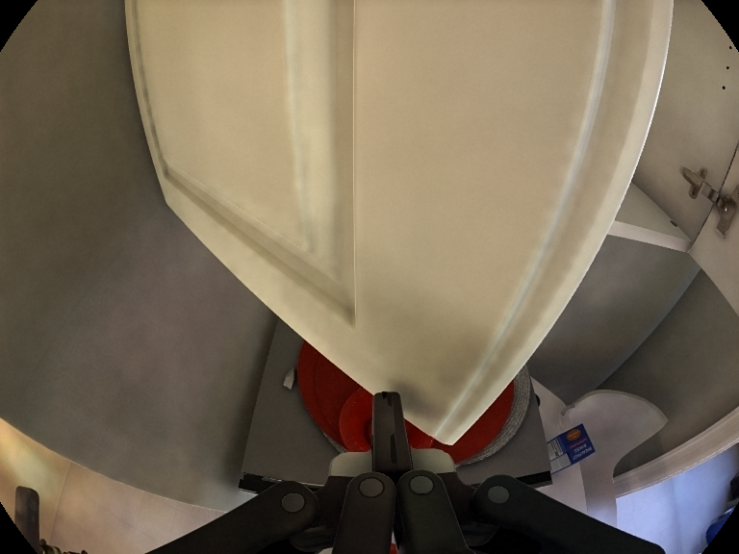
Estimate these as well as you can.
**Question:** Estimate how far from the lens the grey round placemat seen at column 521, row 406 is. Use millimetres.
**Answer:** Somewhere near 480mm.

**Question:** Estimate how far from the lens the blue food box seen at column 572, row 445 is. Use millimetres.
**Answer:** Somewhere near 550mm.

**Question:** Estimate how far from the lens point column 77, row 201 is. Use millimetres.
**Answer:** Somewhere near 156mm.

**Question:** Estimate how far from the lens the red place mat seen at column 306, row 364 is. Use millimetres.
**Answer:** Somewhere near 546mm.

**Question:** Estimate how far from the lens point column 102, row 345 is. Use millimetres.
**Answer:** Somewhere near 194mm.

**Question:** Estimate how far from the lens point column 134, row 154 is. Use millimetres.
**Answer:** Somewhere near 214mm.

